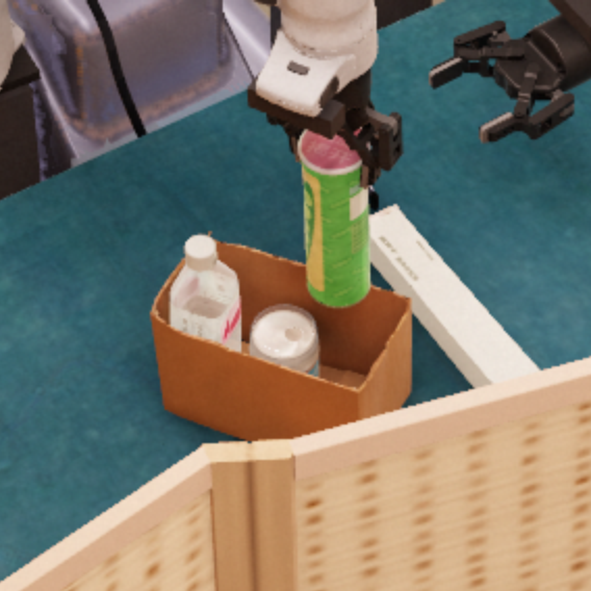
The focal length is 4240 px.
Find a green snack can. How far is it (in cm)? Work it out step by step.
Position in the image: (331, 213)
Endpoints: (305, 236), (369, 233)
Apparent size = sqrt((369 - 305)^2 + (236 - 233)^2) = 64 px
Physical size ≈ 6.2 cm
Distance = focal length * physical size / apparent size = 4240 * 6.2 / 64 = 410.8 cm
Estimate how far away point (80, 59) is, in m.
4.696
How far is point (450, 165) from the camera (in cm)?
456.0
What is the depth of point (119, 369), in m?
4.389
